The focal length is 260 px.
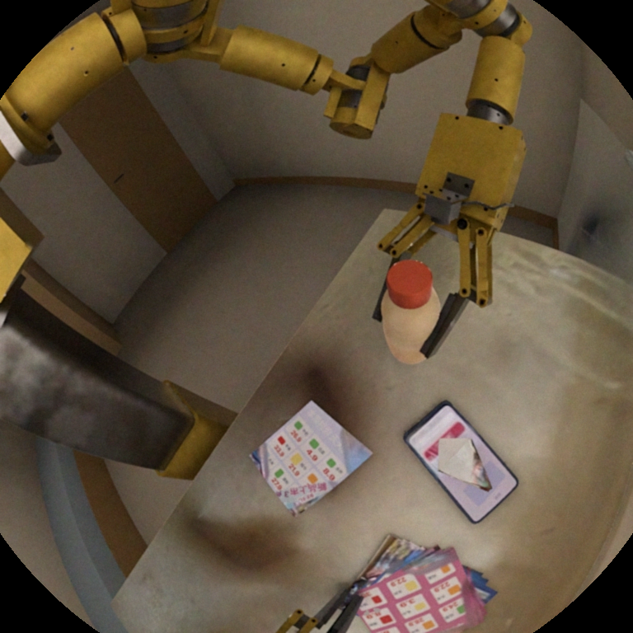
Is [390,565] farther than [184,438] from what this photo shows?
No

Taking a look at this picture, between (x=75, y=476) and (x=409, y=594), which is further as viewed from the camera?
(x=75, y=476)

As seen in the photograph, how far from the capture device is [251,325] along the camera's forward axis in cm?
152.3

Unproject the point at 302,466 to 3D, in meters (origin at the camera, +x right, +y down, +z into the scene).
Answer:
(-0.020, 0.208, 0.327)

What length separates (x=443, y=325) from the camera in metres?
0.227

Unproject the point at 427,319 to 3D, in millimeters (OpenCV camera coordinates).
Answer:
(98, 3, 221)

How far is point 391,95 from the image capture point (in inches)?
44.91

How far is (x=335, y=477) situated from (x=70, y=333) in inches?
17.44

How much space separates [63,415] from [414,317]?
0.443 metres

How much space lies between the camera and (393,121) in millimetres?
1303

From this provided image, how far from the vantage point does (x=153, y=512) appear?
3.383 feet

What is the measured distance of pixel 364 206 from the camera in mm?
1797

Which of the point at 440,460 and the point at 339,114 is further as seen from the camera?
the point at 339,114

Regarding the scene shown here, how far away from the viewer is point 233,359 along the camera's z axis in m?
1.433

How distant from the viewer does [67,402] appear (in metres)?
0.223

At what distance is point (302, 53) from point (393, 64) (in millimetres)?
129

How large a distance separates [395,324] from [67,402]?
411mm
